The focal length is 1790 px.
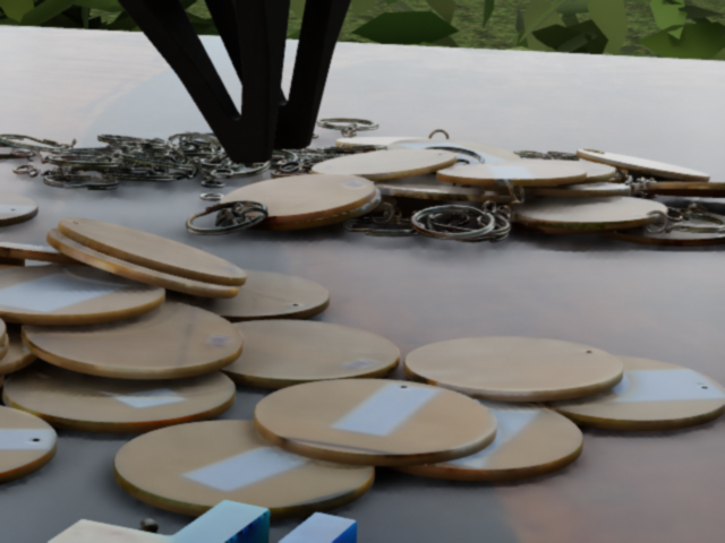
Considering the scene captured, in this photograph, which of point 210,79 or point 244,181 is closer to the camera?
point 210,79

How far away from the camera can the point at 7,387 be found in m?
0.389

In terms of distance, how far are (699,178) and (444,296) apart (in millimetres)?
201

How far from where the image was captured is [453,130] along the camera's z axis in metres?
0.777

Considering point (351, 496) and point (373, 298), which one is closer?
point (351, 496)

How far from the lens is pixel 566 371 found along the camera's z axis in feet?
1.342

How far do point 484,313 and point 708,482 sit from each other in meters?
0.129

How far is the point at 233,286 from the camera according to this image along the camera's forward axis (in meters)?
0.458

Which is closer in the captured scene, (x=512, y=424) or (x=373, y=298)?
(x=512, y=424)

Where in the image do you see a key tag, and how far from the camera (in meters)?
(617, 207), 0.585 meters

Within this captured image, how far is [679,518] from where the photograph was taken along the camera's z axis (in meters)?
0.339

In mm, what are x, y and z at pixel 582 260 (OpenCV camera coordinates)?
(67, -3, 546)

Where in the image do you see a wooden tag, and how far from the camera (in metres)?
(143, 256), 0.444 metres

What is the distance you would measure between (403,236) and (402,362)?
0.456ft

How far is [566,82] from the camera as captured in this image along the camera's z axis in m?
0.953

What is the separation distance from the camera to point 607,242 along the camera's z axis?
572 mm

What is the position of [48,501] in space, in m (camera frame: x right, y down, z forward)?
(-0.058, 0.043, 0.333)

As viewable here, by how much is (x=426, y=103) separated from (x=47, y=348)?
0.477 metres

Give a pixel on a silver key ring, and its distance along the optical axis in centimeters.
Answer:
(255, 205), 56.7 centimeters

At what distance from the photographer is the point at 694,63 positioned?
106.0cm
